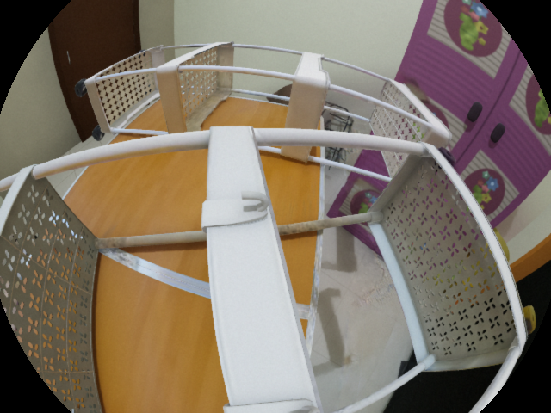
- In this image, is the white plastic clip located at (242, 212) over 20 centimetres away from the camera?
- No
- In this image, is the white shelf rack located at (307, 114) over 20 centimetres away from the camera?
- Yes
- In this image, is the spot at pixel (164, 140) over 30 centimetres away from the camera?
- No
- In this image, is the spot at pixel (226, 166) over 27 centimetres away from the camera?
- No
